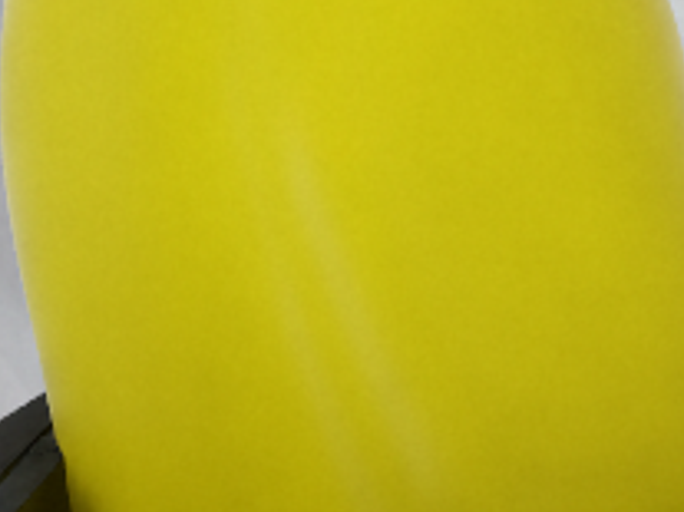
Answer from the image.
- depth of the point at column 114, row 450
(Unit: mm) Use a full sentence.
- Along the camera's viewing axis, the point at column 114, row 450 is 110 mm out.
- How much distance separates the camera from the point at column 649, row 84 in mm? Use a full sentence.
- The distance between the camera and the point at column 649, row 84 comes out to 113 mm.
- Estimate the camera's range to the point at column 160, row 146. (Unit: mm) Use a full sentence.
- Looking through the camera, the point at column 160, row 146 is about 107 mm away.
- From where this photo was taken, how far away is the point at column 513, row 100 in mm? Use a full sentence.
- The estimated depth of the point at column 513, row 100 from the camera is 105 mm.
- How far is the point at column 398, row 97 from me, looking through this camera in mm? Use a full sentence.
- Seen from the camera, the point at column 398, row 97 lies at a depth of 103 mm.
